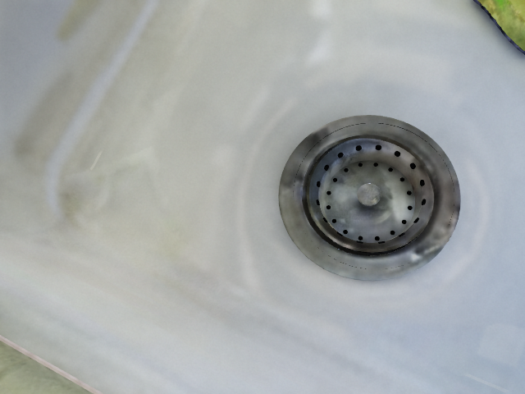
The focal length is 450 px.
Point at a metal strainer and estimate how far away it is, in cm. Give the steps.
Position in the image: (375, 194)
Edges: (306, 195), (433, 195)
Apparent size = 433 - 306 = 127 px
Physical size ≈ 8.1 cm
Distance from the camera = focal length × physical size / apparent size = 450 × 8.1 / 127 = 28.7 cm
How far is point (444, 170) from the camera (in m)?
0.28
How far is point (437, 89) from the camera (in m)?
0.30
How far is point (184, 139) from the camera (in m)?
0.31
